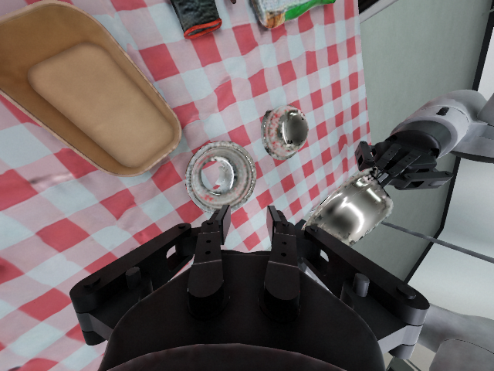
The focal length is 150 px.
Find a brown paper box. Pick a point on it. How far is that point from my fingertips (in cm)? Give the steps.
Where the fingertips would meet: at (248, 217), depth: about 14.8 cm
Brown paper box: at (96, 120), depth: about 20.1 cm
Forward = object depth - fingertip depth = 20.1 - 14.8 = 5.3 cm
Right of the fingertips: about -20.6 cm
Down from the fingertips: about -11.9 cm
Straight-line distance = sqrt(forward^2 + right^2 + down^2) = sqrt(5.3^2 + (-20.6)^2 + (-11.9)^2) = 24.4 cm
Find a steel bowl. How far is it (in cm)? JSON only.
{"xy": [241, 185], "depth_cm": 31.2}
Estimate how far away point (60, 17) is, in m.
0.150
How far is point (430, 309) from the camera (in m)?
0.319
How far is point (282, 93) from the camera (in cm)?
33.2
